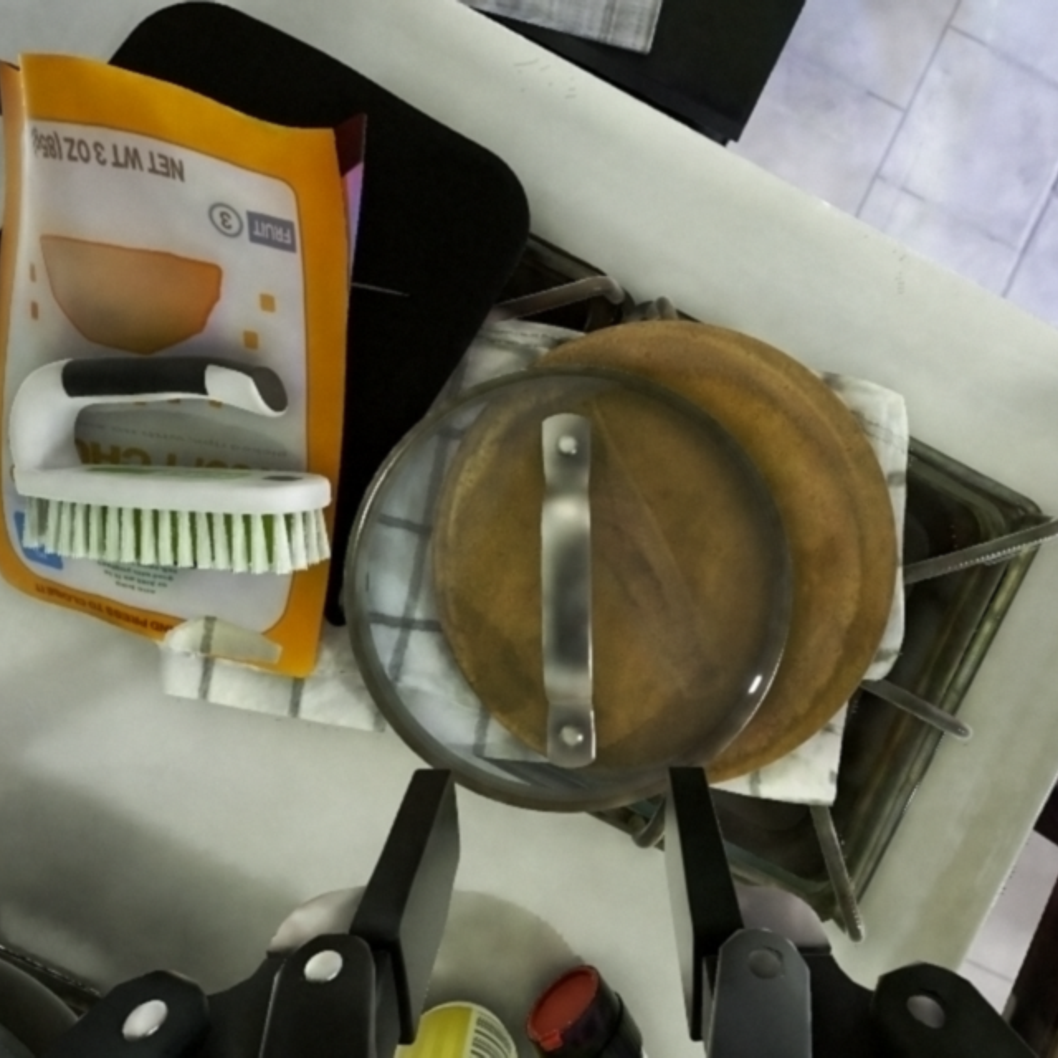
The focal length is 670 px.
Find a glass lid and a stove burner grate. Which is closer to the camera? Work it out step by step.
Glass lid: at (643, 600), depth ≈ 24.0 cm
Stove burner grate: at (1037, 536), depth ≈ 27.8 cm
Compare the depths: 24.0 < 27.8
Closer: glass lid
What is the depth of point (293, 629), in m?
0.252
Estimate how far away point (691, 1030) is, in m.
0.099
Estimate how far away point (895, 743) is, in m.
0.315
